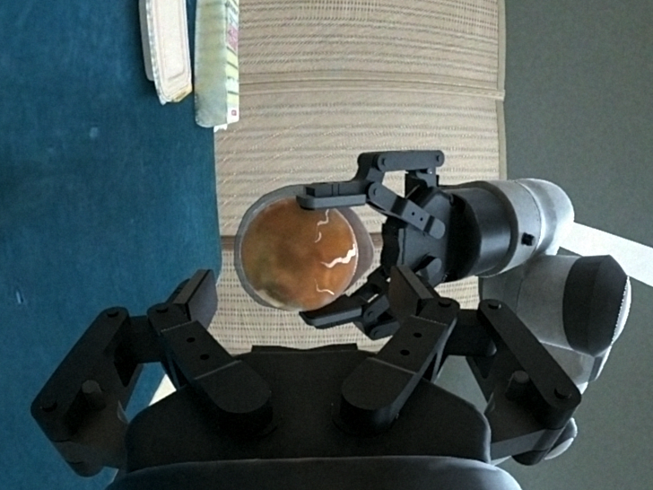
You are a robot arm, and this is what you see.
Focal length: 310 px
1. how far do the fingers have to go forward to get to the white rectangular container @ (169, 31)
Use cm.
25.7 cm
2. alignment move for the white rectangular container @ (169, 31) in cm?
Left: 18.3 cm; up: 23.3 cm
3. Looking at this photo, what's the depth of point (134, 137) in cm?
33.8 cm
4. what sideways move puts the gripper in line with point (134, 137) in cm?
Left: 21.0 cm
5. Would the tool's pointing direction hit within 2 cm of point (316, 326)? (Y/N)
N
